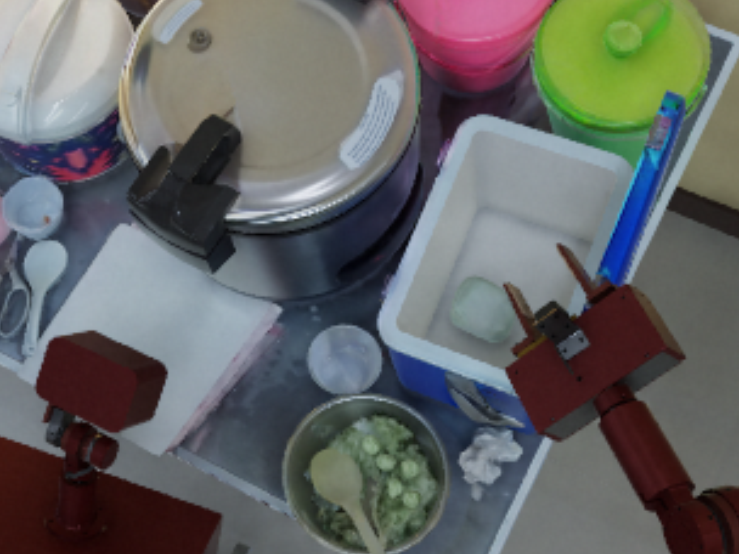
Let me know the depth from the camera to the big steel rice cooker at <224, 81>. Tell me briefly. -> 1.62 metres from the camera.
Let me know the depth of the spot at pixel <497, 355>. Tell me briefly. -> 1.83 metres from the camera.
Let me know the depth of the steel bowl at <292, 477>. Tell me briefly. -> 1.75 metres from the camera.
